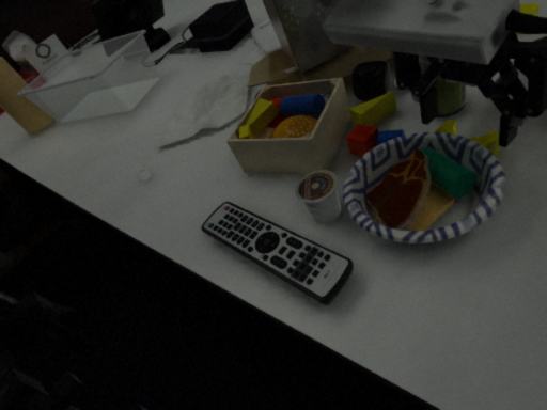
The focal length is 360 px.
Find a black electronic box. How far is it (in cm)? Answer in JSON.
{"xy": [216, 26], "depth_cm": 86.7}
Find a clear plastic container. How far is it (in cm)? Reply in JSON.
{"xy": [104, 76], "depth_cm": 79.6}
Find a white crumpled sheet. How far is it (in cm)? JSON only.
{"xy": [232, 103], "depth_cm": 69.9}
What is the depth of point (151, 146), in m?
0.713
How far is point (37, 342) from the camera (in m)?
1.559
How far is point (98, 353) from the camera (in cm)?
42.4
